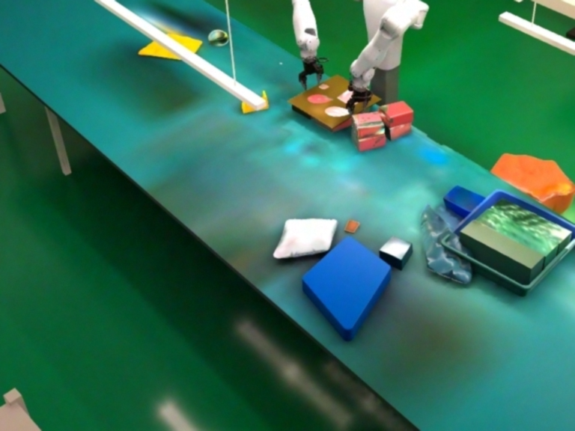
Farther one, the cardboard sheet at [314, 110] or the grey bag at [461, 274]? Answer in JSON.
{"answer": "cardboard sheet"}
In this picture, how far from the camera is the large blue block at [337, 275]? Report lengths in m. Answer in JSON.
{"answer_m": 3.59}
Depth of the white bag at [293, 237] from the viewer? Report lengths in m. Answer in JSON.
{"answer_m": 3.79}
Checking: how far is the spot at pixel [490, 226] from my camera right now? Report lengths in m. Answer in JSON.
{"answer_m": 3.70}
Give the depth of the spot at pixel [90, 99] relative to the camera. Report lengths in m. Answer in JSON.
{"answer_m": 4.76}
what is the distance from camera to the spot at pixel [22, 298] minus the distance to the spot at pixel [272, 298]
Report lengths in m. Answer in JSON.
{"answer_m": 1.10}
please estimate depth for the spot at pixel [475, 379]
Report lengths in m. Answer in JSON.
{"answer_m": 3.25}
